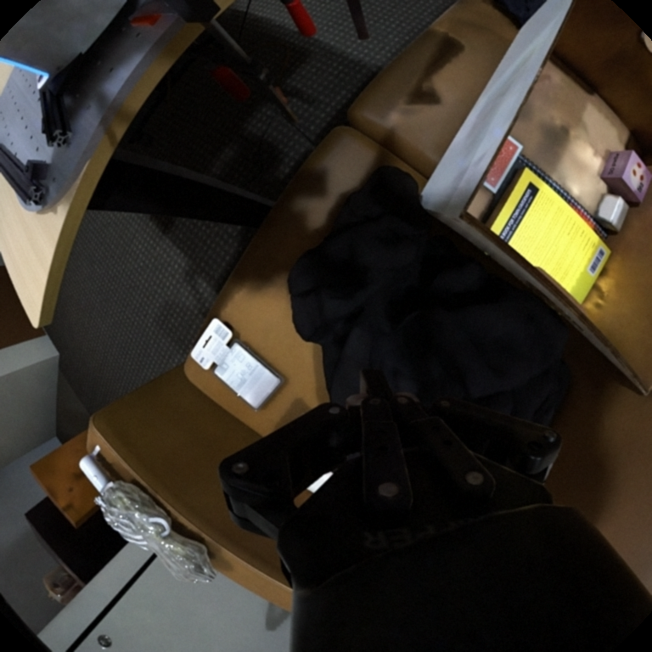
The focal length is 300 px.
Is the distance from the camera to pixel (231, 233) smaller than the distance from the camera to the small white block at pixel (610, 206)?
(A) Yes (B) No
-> (B) No
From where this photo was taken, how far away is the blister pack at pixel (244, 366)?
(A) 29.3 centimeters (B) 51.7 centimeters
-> (B) 51.7 centimeters
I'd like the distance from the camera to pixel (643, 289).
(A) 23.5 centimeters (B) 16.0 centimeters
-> (A) 23.5 centimeters
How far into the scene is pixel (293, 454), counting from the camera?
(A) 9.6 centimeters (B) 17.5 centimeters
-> (A) 9.6 centimeters
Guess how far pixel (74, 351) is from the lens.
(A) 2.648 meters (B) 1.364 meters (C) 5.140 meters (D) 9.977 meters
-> (B) 1.364 meters
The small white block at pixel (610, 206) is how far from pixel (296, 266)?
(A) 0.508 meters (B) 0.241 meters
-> (A) 0.508 meters
